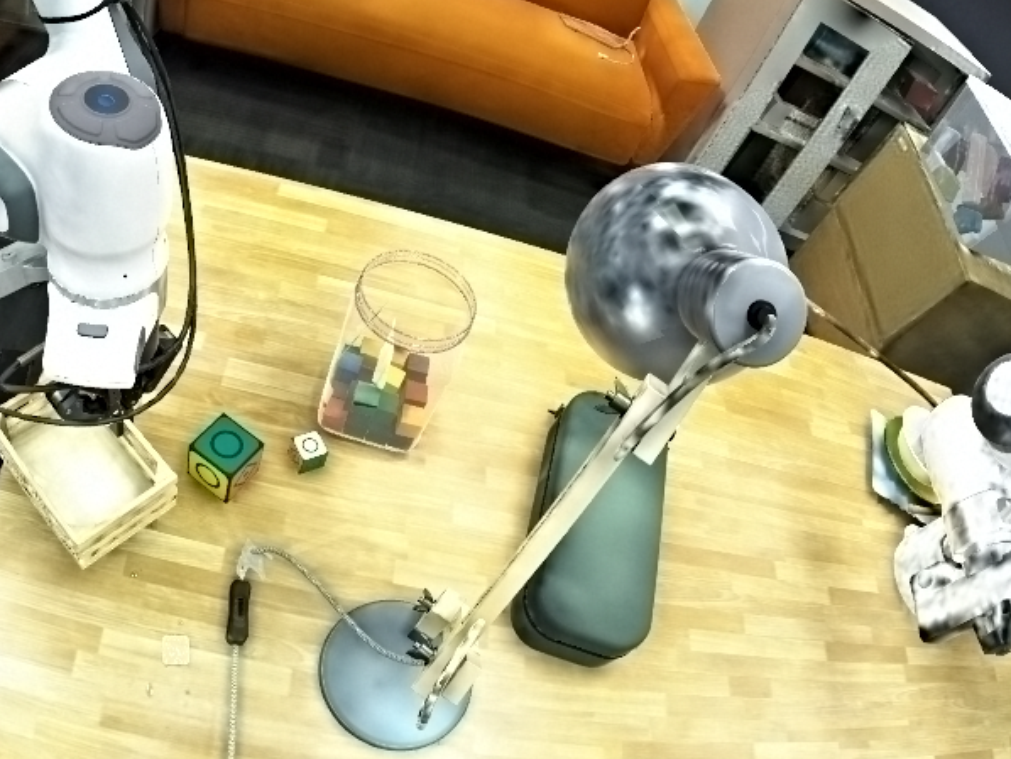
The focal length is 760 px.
Q: Okay, and how long is the clear plastic jar near (411, 345) (m)?
A: 0.212 meters.
Q: What gripper opening do I need for the clear plastic jar near (411, 345) (m)?
A: 0.116 meters.
